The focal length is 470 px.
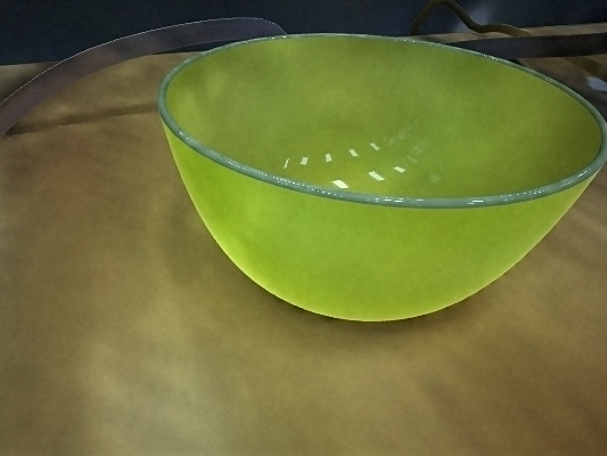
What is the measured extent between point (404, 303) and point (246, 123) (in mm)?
96

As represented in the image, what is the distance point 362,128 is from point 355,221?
0.112 m

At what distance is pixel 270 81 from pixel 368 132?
45mm

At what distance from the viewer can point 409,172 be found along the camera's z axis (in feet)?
0.622

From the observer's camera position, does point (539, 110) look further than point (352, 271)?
Yes

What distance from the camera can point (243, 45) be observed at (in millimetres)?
165

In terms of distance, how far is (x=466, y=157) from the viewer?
0.175 metres

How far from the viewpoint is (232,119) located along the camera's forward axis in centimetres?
17.0

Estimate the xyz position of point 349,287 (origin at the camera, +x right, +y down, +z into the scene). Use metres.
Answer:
(0.010, 0.014, 0.107)

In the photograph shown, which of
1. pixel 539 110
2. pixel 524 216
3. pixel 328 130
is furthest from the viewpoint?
pixel 328 130

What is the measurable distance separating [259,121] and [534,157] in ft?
0.315

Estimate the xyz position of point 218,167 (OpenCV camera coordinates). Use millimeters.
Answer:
(-18, -13, 96)

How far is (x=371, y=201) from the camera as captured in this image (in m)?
0.086

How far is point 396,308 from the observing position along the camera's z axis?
0.379ft

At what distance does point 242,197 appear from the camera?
97mm

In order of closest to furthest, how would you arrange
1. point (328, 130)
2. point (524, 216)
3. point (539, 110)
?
1. point (524, 216)
2. point (539, 110)
3. point (328, 130)

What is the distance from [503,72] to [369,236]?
0.104 meters

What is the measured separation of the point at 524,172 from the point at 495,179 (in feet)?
0.040

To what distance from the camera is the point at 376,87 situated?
0.188m

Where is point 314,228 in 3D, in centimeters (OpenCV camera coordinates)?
(0.2, 0.0, 9.4)

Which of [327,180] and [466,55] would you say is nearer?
[466,55]

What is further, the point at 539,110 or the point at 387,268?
the point at 539,110

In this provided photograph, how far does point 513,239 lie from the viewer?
10.0cm
